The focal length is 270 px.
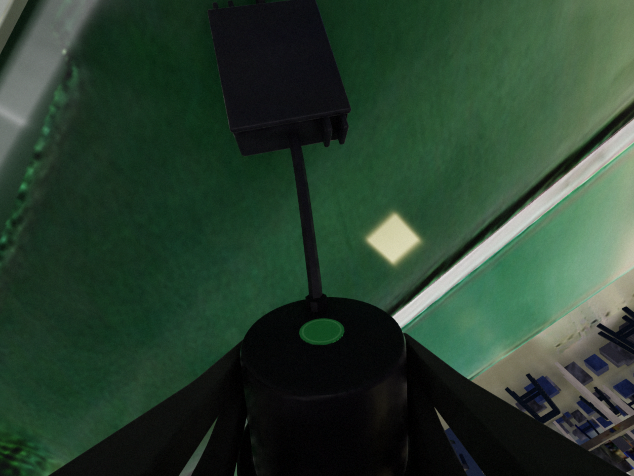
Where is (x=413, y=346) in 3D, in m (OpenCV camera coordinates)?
(0.032, 0.036, 0.089)

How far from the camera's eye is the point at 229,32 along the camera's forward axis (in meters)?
0.13

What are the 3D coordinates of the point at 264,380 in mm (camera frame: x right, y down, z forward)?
(-14, 38, 72)

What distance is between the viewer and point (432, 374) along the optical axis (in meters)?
0.07

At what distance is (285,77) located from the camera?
128 mm

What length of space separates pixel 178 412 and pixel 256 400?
0.02m

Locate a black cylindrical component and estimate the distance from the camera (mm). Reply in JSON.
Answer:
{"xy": [346, 407], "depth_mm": 67}

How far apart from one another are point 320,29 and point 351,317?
0.465 ft

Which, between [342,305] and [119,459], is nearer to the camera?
[119,459]

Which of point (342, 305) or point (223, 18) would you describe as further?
point (223, 18)

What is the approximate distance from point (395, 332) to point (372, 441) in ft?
0.10

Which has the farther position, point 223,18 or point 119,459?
point 223,18

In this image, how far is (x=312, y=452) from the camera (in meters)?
0.07

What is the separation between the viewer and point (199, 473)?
7.8cm

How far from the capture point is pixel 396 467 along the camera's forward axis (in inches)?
3.15

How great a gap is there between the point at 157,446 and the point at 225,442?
42mm

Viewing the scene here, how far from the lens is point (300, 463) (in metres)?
0.07

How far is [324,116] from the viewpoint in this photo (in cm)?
12.6
